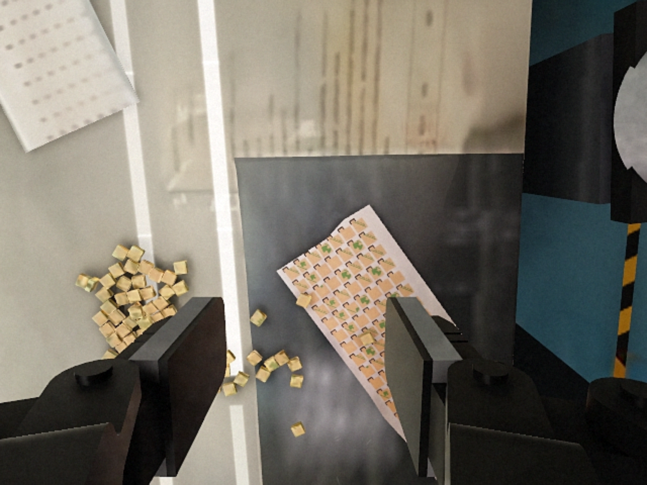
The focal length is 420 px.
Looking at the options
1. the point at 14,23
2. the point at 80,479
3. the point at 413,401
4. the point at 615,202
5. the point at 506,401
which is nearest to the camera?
the point at 80,479

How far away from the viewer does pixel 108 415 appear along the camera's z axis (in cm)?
5.2

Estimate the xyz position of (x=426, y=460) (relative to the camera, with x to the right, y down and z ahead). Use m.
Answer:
(0.018, 0.038, 0.073)

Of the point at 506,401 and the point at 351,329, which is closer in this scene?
the point at 506,401

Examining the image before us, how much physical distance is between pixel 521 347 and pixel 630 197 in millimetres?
518

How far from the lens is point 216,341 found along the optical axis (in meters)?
0.100

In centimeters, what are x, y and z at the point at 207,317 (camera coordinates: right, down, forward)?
(-2.5, 1.7, 9.2)

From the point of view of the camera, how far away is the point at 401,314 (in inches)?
3.54

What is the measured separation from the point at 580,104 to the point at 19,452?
45.1cm

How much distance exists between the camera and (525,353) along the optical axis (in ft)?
2.514

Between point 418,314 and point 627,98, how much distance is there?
342 millimetres

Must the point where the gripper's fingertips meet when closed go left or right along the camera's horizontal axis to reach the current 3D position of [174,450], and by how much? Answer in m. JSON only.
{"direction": "left", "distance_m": 0.021}

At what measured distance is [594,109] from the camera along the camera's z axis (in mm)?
360

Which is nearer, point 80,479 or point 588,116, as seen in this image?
point 80,479

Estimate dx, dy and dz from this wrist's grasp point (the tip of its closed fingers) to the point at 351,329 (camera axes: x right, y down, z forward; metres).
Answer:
(0.030, 0.055, 0.278)

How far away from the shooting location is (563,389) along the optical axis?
64.4 cm

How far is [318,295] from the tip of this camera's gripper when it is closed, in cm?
27.2

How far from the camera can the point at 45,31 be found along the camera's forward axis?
1.081ft

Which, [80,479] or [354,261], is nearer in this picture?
[80,479]

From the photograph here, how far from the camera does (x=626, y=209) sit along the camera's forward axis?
1.148 feet

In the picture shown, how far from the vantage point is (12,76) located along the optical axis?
33.5cm

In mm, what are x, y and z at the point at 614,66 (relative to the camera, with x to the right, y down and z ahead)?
(239, -145, 345)

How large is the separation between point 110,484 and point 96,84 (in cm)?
36.8

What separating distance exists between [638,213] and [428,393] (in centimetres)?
36.9

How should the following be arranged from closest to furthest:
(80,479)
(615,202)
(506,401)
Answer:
(80,479) → (506,401) → (615,202)

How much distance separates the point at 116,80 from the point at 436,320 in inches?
13.44

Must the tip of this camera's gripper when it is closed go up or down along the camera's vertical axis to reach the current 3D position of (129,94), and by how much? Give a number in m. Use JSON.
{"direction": "up", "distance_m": 0.144}
